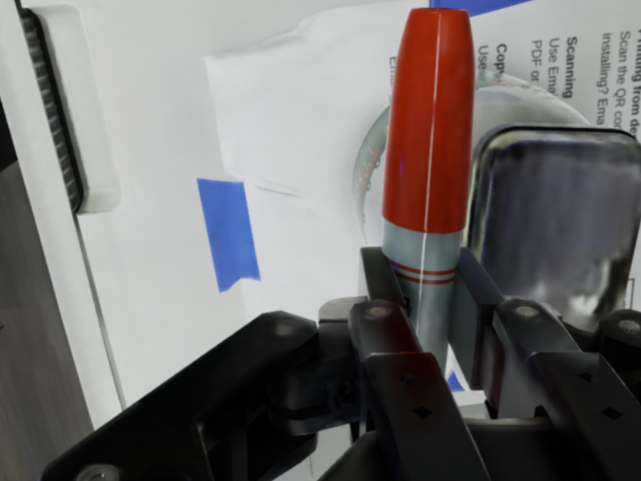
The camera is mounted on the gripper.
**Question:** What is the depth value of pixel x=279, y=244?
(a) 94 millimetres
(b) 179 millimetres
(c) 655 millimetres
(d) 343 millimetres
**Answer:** d

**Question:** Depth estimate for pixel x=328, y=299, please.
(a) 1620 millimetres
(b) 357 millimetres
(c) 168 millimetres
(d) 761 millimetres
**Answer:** b

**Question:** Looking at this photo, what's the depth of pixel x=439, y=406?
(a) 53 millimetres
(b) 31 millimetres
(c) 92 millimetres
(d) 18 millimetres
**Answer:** c

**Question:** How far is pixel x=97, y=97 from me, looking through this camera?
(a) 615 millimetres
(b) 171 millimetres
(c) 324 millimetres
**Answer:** c

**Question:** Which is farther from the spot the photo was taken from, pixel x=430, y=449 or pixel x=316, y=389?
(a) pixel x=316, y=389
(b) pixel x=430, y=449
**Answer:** a

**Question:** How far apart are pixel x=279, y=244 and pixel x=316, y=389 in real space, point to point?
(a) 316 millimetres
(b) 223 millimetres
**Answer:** b

